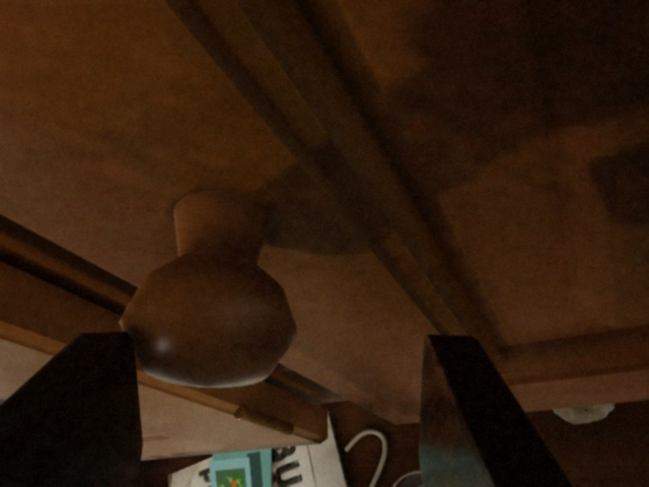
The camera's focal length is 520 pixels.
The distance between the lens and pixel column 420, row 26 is 0.068 m.
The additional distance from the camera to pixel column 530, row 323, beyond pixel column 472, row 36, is 0.092 m.
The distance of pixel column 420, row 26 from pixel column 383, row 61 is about 0.007 m.
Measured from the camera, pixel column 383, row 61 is 0.073 m away.
